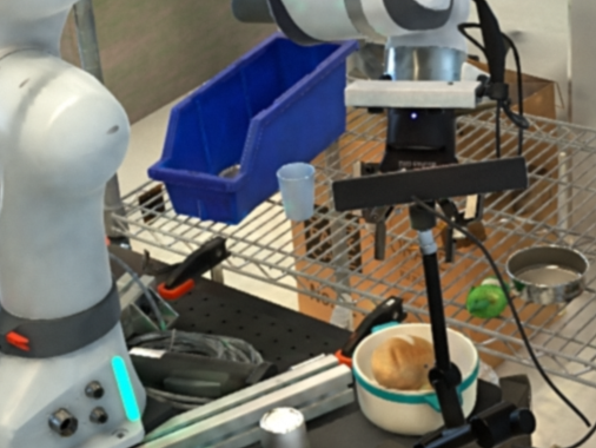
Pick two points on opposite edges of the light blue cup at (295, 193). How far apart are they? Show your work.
True size ≈ 7.8 cm
Opposite edges: (295, 162), (295, 221)
Apparent size = 221 - 162 = 59 px
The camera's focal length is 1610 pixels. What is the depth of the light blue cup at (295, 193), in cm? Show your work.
Distance = focal length * true size / apparent size = 1610 * 7.8 / 59 = 212.8 cm
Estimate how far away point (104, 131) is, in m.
1.375
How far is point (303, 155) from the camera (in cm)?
225.3
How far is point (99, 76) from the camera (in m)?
2.118
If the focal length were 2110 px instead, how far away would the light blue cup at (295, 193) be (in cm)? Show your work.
Distance = focal length * true size / apparent size = 2110 * 7.8 / 59 = 278.9 cm
